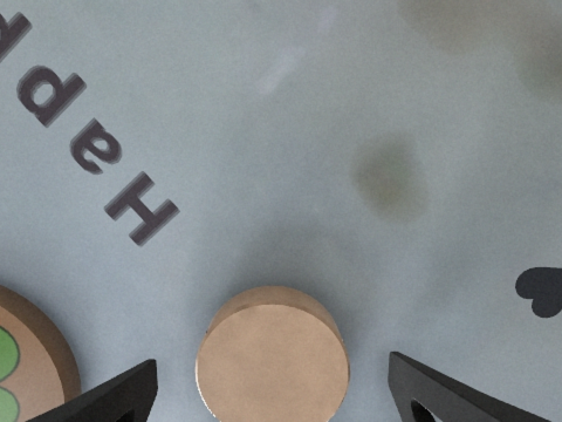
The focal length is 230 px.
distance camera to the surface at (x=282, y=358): 8.2 centimeters
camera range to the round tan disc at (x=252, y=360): 8.2 centimeters
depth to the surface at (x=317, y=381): 8.3 centimeters
